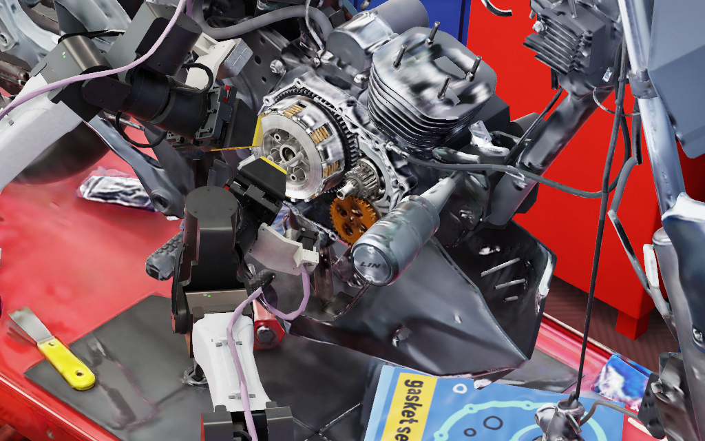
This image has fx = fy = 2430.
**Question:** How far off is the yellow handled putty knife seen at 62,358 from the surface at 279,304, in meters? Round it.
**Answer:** ~0.3 metres

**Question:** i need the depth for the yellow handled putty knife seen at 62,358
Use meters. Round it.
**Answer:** ~3.2 metres

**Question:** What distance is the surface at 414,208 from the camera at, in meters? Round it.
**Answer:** ~2.7 metres

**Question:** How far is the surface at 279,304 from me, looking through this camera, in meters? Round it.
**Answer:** ~3.3 metres

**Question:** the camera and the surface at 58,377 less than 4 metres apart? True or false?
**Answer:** true

